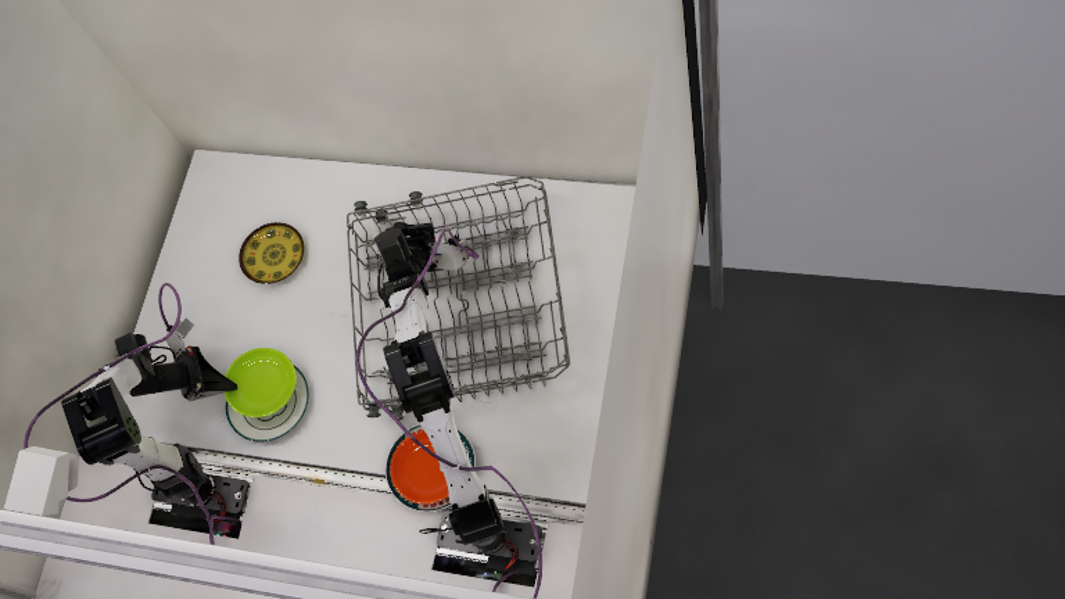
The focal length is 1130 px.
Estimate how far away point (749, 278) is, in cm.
314.5
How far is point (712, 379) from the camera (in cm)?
304.5
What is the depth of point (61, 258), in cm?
227.3
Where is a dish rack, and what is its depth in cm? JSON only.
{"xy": [418, 198], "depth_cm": 241.3}
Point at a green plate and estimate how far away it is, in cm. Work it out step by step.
Location: (269, 386)
Opposite edges: (260, 348), (260, 417)
Size in the image = 417 - 348 = 69 px
Actual size ~ 15.0 cm
Distance from the camera = focal length * actual size / size in the image = 1130 * 15.0 / 69 = 245.7 cm
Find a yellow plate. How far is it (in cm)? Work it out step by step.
Location: (275, 259)
Opposite edges: (247, 277), (295, 228)
Size in the image = sqrt((295 - 247)**2 + (277 - 228)**2) = 69 px
Actual size ~ 15.1 cm
Distance from the camera = focal length * actual size / size in the image = 1130 * 15.1 / 69 = 247.3 cm
